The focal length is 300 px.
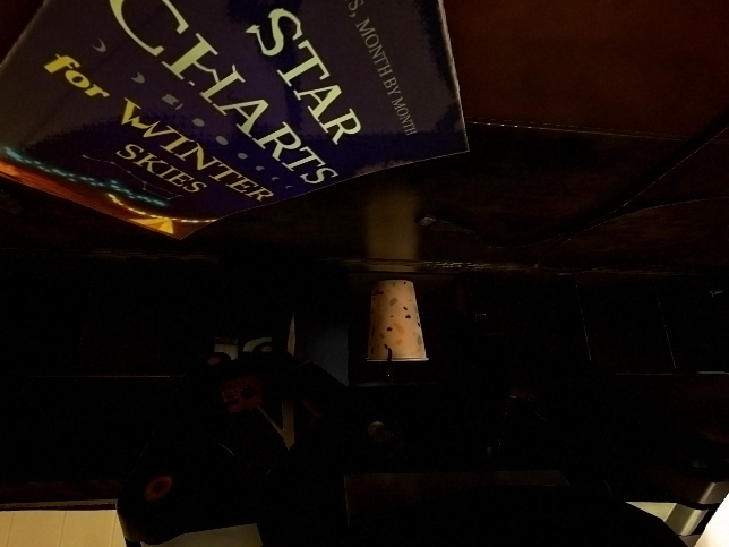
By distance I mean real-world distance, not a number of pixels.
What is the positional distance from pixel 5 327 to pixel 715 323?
0.967 metres

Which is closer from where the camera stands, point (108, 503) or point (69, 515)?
point (108, 503)

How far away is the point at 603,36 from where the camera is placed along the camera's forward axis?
0.124 metres

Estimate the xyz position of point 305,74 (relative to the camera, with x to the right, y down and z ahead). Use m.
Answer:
(-0.019, -0.061, 0.092)

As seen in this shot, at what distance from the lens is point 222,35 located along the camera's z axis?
79 mm

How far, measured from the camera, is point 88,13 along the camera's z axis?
0.072 meters

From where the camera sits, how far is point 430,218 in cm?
24.9

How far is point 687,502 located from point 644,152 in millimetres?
186

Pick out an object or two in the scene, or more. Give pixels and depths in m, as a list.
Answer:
- speckled paper cup [400,318]: 0.404 m
- black usb cable [423,219]: 0.248 m

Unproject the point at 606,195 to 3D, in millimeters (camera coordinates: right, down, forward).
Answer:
(172, -56, 238)

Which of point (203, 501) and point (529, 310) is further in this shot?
point (529, 310)

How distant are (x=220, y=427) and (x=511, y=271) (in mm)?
398

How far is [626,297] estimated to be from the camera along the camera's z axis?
491 millimetres

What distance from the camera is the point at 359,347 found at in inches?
23.40

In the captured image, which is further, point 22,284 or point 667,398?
point 667,398

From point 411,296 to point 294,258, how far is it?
0.181 metres

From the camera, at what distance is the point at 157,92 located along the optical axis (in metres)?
0.092

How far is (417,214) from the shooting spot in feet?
0.835
